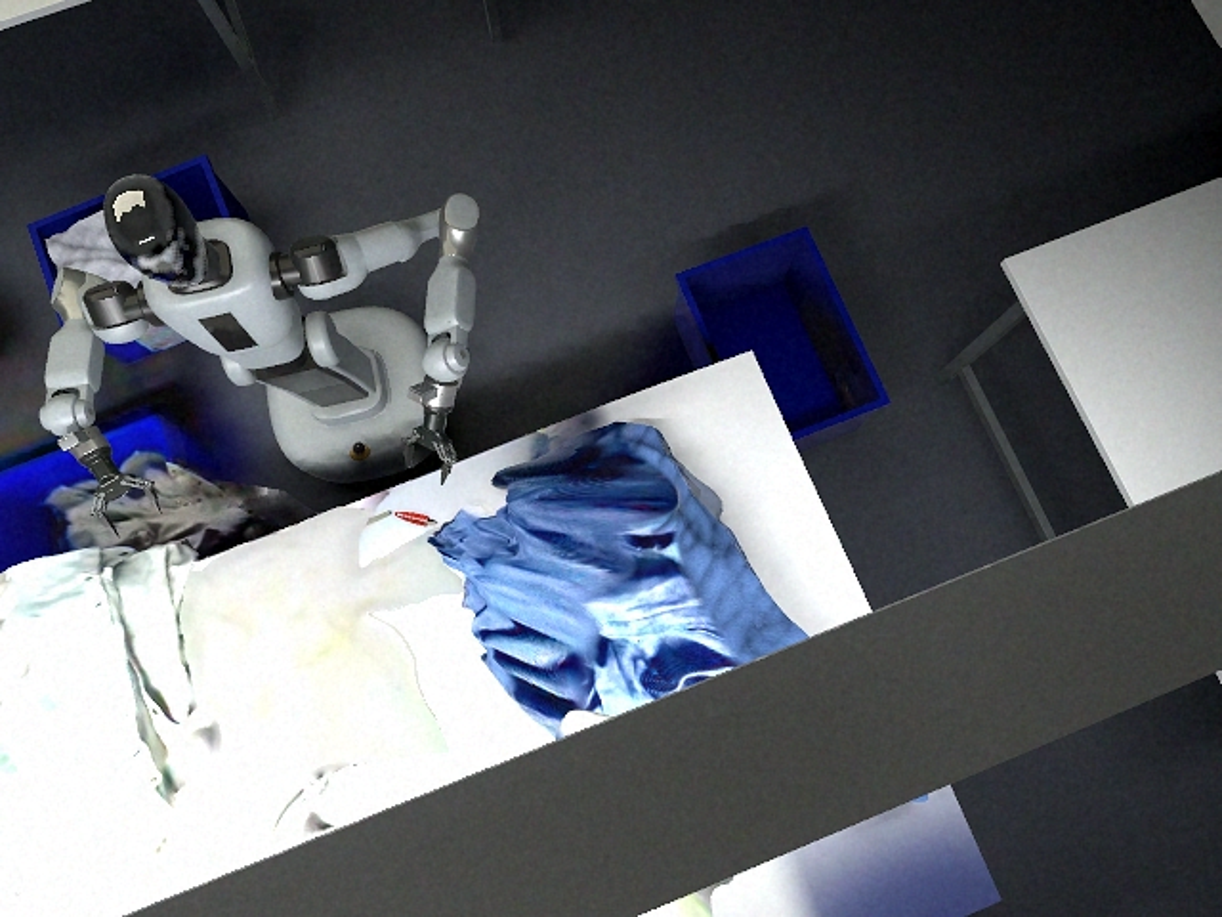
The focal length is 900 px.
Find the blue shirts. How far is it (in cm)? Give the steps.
Position in the image: (640, 457)
Edges: (614, 519), (634, 424)
Size in pixels = sqrt((634 - 614)^2 + (519 - 424)^2) = 97 px
Real size: about 24.5 cm
Distance from the camera = focal length * real size / size in pixels = 900 * 24.5 / 97 = 227.3 cm
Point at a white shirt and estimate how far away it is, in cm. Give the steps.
Position in the image: (310, 698)
Edges: (309, 517), (342, 762)
Size in pixels = sqrt((342 - 309)^2 + (762 - 517)^2) = 247 px
Real size: about 58.7 cm
Distance from the camera = focal length * real size / size in pixels = 900 * 58.7 / 247 = 213.9 cm
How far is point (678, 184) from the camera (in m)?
3.381
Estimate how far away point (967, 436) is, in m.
3.155
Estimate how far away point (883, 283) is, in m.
3.285
